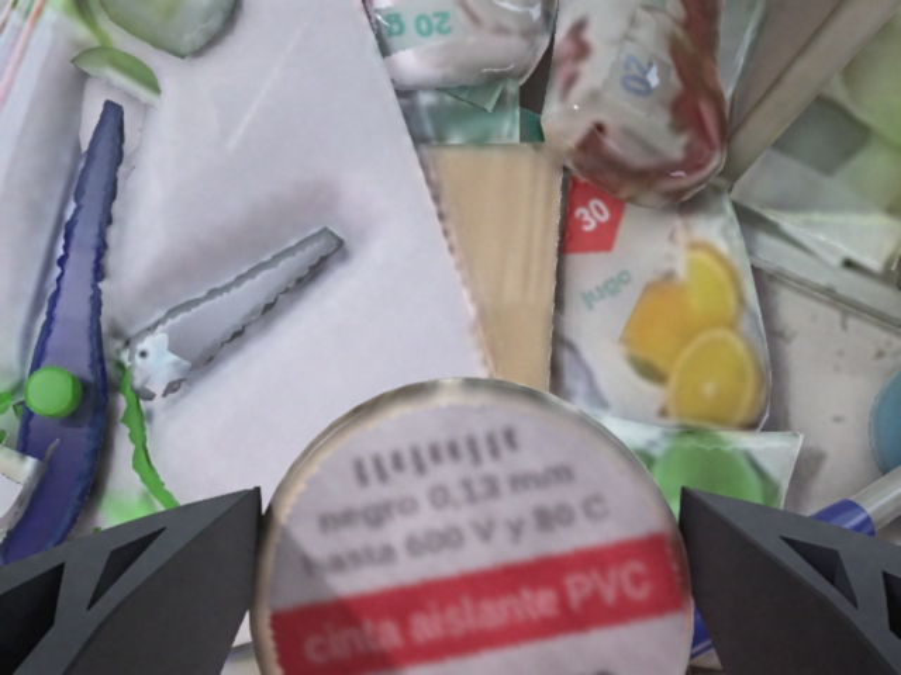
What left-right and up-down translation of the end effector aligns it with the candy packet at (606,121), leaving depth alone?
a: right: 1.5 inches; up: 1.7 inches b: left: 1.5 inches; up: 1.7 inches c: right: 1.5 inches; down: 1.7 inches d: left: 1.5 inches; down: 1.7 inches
a
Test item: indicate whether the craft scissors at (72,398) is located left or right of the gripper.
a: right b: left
b
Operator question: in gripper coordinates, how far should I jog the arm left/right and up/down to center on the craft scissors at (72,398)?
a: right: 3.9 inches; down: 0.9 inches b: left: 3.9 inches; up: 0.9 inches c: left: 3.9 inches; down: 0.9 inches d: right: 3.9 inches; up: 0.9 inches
c
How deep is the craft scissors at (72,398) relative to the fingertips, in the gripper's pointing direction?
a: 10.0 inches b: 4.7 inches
b
